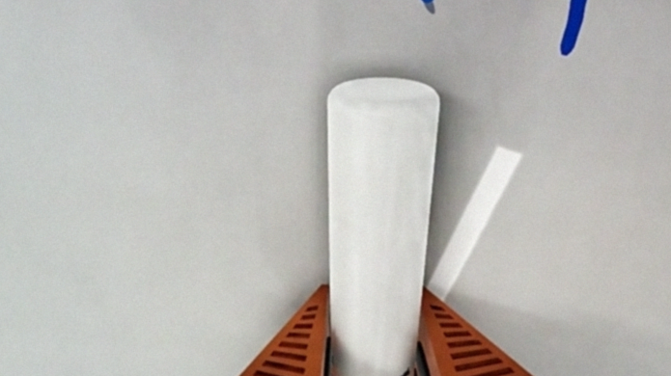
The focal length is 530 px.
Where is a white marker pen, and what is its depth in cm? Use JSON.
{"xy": [387, 188], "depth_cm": 8.1}
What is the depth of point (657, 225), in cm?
10.9
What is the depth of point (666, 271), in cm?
11.5
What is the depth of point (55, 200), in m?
0.10
